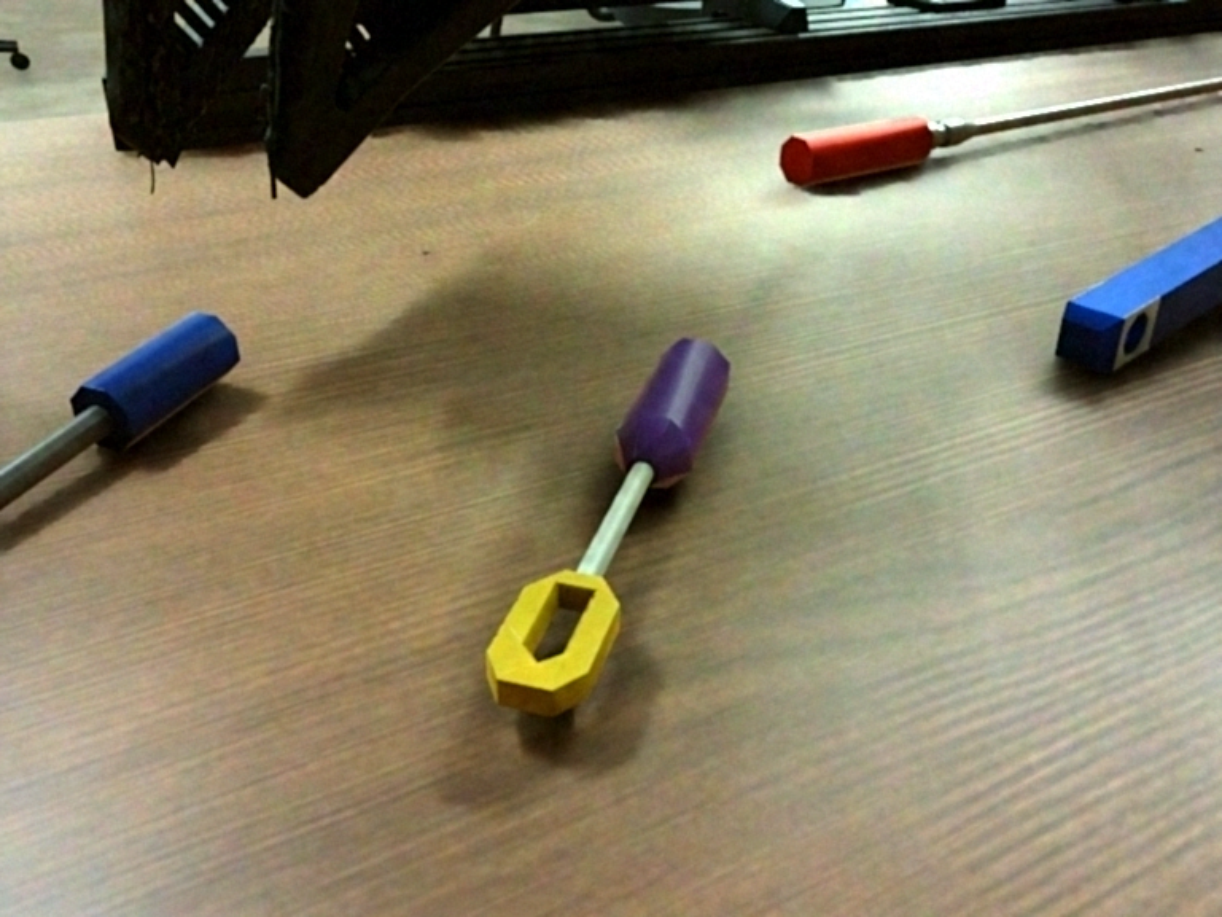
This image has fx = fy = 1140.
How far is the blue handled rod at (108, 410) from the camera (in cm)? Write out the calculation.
Real size: about 1.5 cm
Opposite edges: (86, 380), (133, 443)
Size in pixels = sqrt((133 - 86)^2 + (443 - 380)^2) = 79 px
Depth = focal length * real size / size in pixels = 1140 * 1.5 / 79 = 21.6 cm
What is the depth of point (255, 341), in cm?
27.0
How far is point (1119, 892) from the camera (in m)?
0.139
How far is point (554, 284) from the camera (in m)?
0.307
